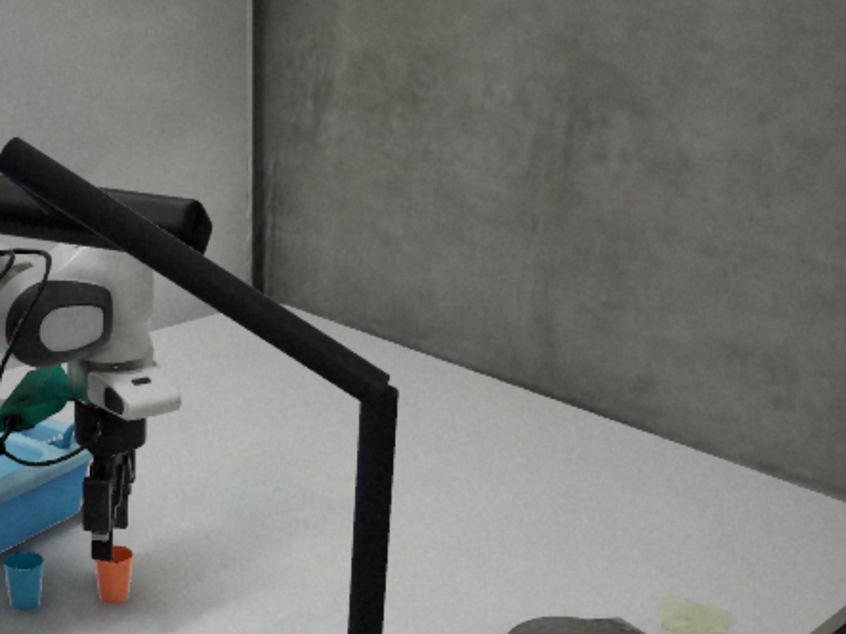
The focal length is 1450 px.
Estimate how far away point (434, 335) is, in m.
2.341
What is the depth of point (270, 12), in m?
2.425
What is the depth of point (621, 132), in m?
2.010
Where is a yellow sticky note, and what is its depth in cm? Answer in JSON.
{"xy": [697, 629], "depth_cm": 157.8}
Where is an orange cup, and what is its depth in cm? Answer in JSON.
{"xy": [107, 587], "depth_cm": 156.4}
